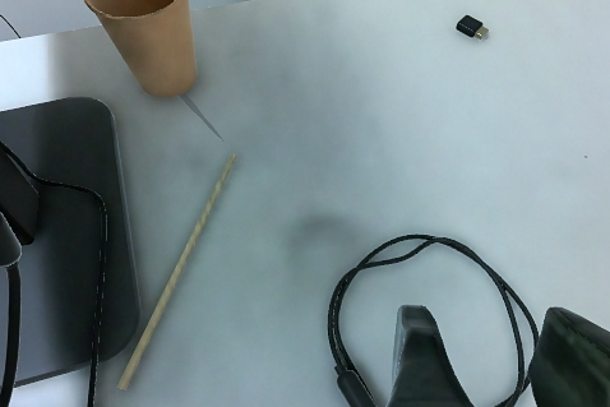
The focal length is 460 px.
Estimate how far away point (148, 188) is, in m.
0.36
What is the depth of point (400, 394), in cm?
7.4
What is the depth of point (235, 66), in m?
0.41
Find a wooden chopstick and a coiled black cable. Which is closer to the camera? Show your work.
Wooden chopstick: pixel (152, 324), depth ≈ 30.3 cm
Coiled black cable: pixel (361, 396), depth ≈ 27.4 cm
Compare the depths: 27.4 < 30.3
Closer: coiled black cable
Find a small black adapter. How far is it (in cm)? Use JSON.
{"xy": [471, 26], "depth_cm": 42.5}
